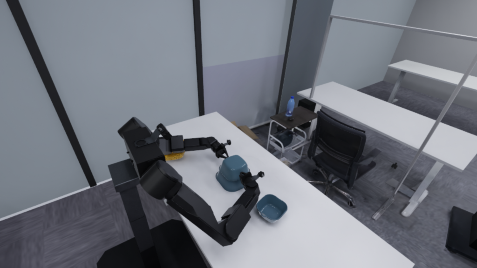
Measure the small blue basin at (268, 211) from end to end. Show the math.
Real span ≈ 15.4 cm
Endpoints: (262, 198), (281, 217)
Span in pixels = √((281 − 262)² + (217 − 198)²) = 27 px
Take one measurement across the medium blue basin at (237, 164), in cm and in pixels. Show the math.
Real span ≈ 16.1 cm
Endpoints: (223, 175), (244, 160)
Span in pixels = √((244 − 223)² + (175 − 160)²) = 26 px
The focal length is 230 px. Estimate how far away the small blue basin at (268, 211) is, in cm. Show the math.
Distance from the camera = focal length × real span ÷ span in pixels = 230 × 15.4 ÷ 27 = 131.2 cm
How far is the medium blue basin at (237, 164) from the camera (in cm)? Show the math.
Distance from the camera = focal length × real span ÷ span in pixels = 230 × 16.1 ÷ 26 = 142.4 cm
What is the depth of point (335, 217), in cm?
130.3
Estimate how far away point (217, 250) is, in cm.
111.3
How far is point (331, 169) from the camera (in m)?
2.169
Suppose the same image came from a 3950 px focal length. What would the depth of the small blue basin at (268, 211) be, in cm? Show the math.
Distance from the camera = focal length × real span ÷ span in pixels = 3950 × 15.4 ÷ 27 = 2253.0 cm
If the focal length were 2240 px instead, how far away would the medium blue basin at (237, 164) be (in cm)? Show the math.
Distance from the camera = focal length × real span ÷ span in pixels = 2240 × 16.1 ÷ 26 = 1387.1 cm
